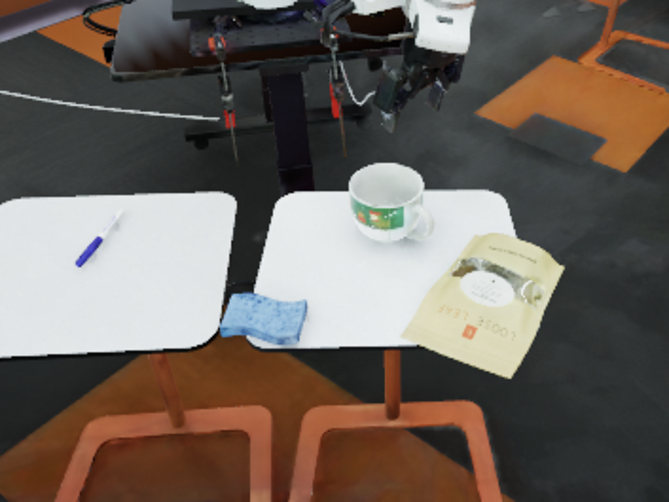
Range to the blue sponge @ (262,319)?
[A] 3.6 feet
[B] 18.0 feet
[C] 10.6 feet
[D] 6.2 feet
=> A
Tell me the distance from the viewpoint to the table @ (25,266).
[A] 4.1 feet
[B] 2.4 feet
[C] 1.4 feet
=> A
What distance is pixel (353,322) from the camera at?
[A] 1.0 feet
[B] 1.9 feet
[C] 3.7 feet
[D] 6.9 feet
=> C
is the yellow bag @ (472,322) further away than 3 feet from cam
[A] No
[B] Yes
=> B
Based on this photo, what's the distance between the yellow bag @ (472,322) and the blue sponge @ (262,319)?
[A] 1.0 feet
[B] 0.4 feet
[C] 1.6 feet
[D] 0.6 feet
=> A
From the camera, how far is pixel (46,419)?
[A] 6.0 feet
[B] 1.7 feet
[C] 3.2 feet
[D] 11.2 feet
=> A
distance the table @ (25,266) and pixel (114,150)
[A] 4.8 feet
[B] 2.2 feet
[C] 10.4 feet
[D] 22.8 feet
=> A
